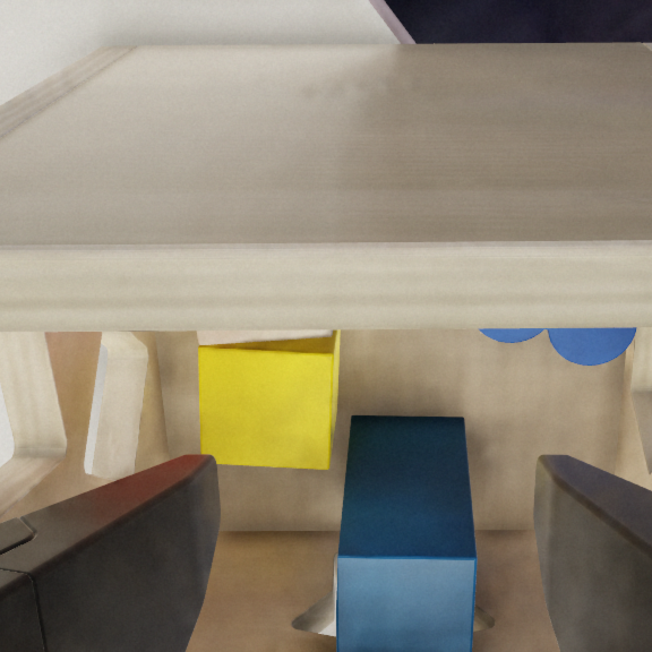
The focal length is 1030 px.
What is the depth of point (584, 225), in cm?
12.1
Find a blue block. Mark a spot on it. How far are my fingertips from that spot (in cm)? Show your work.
Where the fingertips would meet: at (376, 479), depth ≈ 13.7 cm
Blue block: at (397, 463), depth ≈ 24.8 cm
Ahead = object depth - fingertip depth = 24.8 - 13.7 = 11.1 cm
Right of the fingertips ≈ 0.2 cm
Down from the fingertips ≈ 1.3 cm
Distance = √(ahead² + right² + down²) = √(11.1² + 0.2² + 1.3²) = 11.2 cm
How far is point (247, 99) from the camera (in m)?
0.188
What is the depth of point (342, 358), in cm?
26.3
